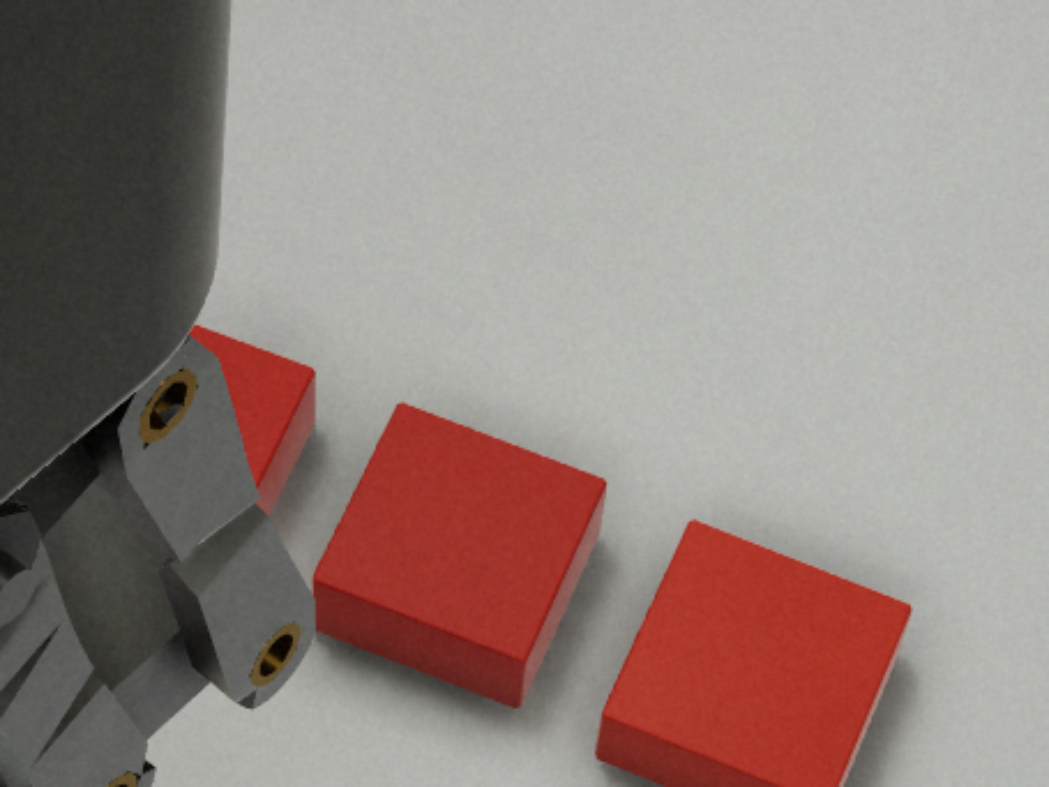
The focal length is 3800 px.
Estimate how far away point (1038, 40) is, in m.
0.517
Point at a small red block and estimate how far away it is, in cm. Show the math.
Location: (432, 518)
Opposite edges: (411, 669), (501, 438)
Span in pixels = √((501 − 411)² + (669 − 438)²) = 248 px
Actual span ≈ 3.0 cm
Depth = focal length × actual span ÷ span in pixels = 3800 × 3.0 ÷ 248 = 46.0 cm
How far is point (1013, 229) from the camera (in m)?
0.502
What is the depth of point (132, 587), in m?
0.298
